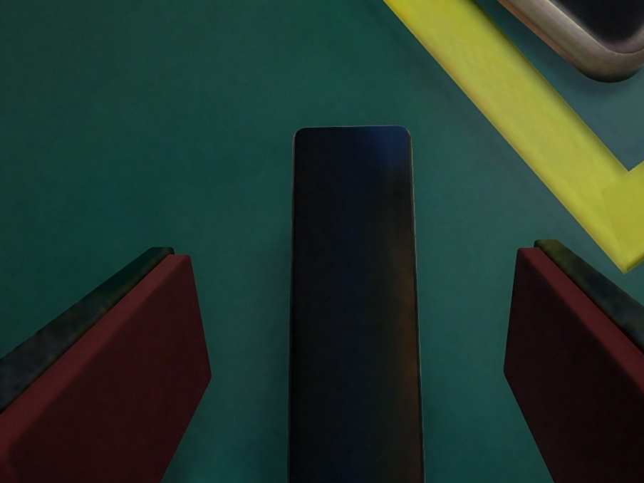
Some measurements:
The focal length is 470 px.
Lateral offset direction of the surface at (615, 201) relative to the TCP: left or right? Right.
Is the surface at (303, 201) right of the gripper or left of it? Left.
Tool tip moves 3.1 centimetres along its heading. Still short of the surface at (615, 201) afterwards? Yes.
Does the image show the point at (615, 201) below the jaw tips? No.
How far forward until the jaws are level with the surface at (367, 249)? 13 millimetres.
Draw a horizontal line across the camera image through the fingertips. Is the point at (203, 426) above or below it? Below.
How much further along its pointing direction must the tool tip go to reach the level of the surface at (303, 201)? 19 millimetres.
